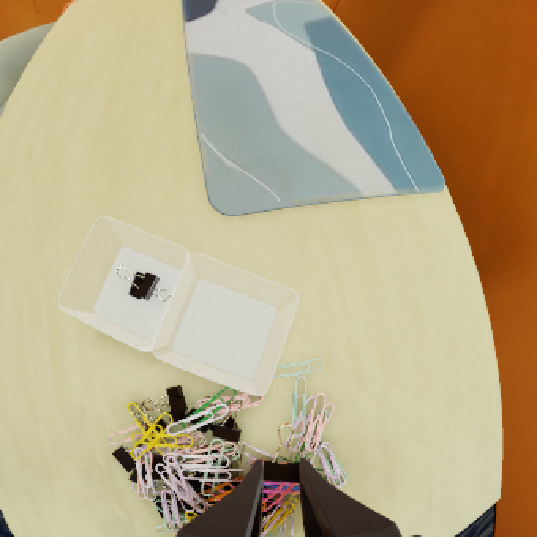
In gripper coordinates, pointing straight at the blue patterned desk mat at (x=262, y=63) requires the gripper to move up.
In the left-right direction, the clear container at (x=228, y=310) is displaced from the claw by 3.9cm left.
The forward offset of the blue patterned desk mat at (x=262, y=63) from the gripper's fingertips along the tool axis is 20.9cm.
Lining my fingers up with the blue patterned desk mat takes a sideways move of 1.7cm left.
